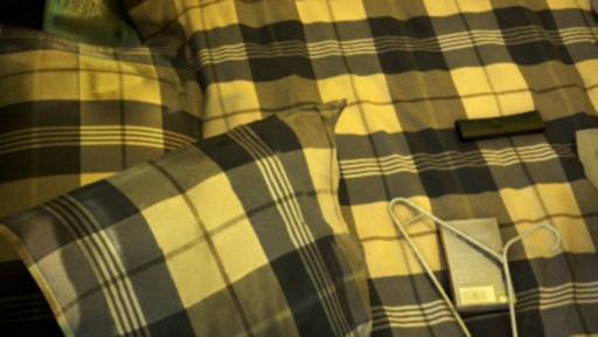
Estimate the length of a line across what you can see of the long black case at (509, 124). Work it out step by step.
True size ≈ 19.1 cm
Edges: (456, 131), (542, 121)
Size in pixels = √((542 - 456)² + (131 - 121)²) = 87 px
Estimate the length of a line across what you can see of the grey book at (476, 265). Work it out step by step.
True size ≈ 9.8 cm
Edges: (447, 271), (500, 262)
Size in pixels = √((500 - 447)² + (271 - 262)²) = 54 px
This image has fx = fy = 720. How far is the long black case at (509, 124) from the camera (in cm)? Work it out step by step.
Depth = focal length · true size / size in pixels = 720 · 19.1 / 87 = 158.1 cm
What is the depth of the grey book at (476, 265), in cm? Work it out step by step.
Depth = focal length · true size / size in pixels = 720 · 9.8 / 54 = 130.7 cm
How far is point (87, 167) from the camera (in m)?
1.263
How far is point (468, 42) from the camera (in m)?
1.623
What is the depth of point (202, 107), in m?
1.455
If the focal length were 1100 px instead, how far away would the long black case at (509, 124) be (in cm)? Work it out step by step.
Depth = focal length · true size / size in pixels = 1100 · 19.1 / 87 = 241.5 cm
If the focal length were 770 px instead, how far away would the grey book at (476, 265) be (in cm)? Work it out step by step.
Depth = focal length · true size / size in pixels = 770 · 9.8 / 54 = 139.7 cm
